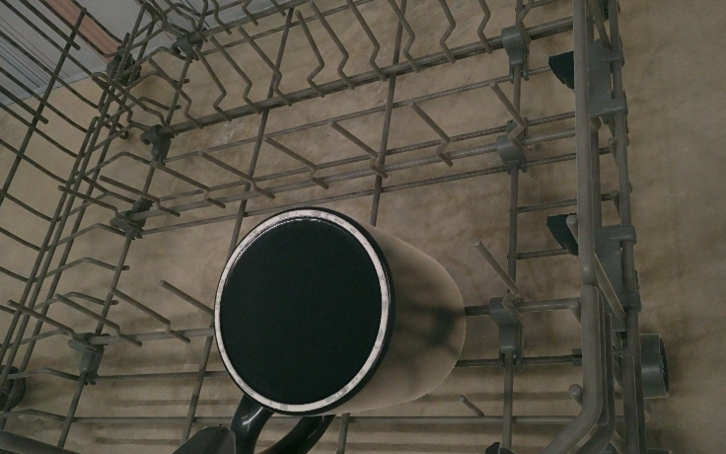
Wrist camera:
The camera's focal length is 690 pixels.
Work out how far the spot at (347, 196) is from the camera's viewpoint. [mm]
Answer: 446 millimetres.
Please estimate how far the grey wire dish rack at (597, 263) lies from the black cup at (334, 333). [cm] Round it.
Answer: 10 centimetres.
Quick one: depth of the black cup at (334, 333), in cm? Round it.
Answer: 26 centimetres.
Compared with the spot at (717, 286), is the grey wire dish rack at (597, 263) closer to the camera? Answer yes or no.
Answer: Yes.
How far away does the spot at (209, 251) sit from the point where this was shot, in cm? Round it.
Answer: 54 centimetres.
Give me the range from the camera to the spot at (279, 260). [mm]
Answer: 281 millimetres.
